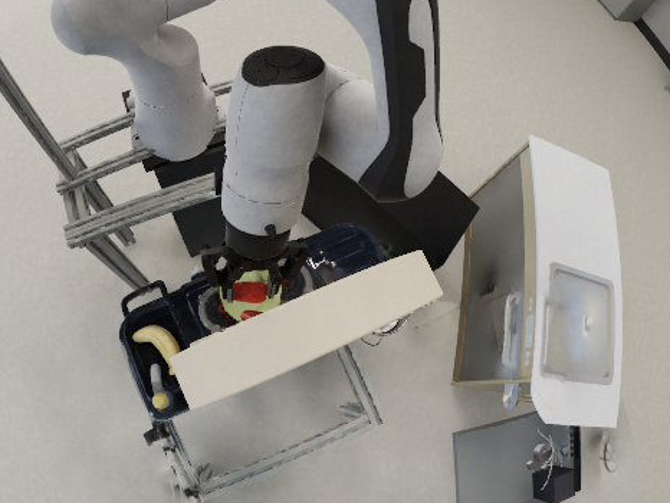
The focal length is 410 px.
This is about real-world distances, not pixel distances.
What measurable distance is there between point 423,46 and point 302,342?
0.764ft

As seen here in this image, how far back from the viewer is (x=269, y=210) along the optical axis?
389 mm

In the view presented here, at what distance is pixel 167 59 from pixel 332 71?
0.26 metres

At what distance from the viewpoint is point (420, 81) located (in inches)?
11.52

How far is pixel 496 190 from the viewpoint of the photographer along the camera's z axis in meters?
1.21

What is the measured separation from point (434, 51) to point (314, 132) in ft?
0.41

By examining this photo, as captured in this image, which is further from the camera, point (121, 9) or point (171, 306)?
point (171, 306)

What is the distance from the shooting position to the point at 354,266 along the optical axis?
27.04 inches

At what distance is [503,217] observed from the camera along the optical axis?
3.739 feet

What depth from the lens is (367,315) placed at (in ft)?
0.97

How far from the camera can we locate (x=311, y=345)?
0.28m

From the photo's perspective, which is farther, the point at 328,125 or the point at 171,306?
the point at 171,306

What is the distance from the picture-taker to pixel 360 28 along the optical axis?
25.7 cm

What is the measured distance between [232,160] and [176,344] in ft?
1.16

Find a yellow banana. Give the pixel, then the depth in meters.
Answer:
(150,332), 0.578 meters

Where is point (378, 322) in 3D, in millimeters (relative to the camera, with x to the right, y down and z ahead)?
(33, 52, 296)

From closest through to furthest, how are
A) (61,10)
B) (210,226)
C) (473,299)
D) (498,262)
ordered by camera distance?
(61,10), (210,226), (498,262), (473,299)

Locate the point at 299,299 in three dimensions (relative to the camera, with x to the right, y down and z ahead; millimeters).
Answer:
(-25, 34, 286)
